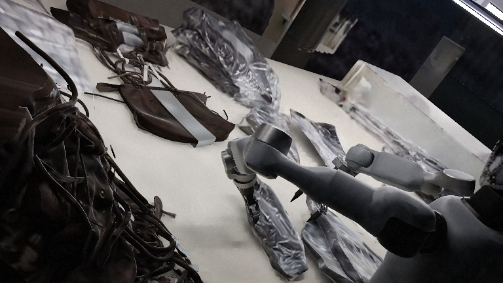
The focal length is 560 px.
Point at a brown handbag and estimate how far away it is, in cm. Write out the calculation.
Pixel: (170, 109)
Edge pixels: (117, 84), (228, 136)
Size in the image = √((228 − 117)² + (136 − 84)²) = 123 px
Physical size ≈ 49.6 cm
Distance = focal length × physical size ÷ size in the image = 560 × 49.6 ÷ 123 = 225.8 cm
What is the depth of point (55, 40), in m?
2.27
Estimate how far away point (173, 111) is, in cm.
230.7
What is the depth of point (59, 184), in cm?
112.1
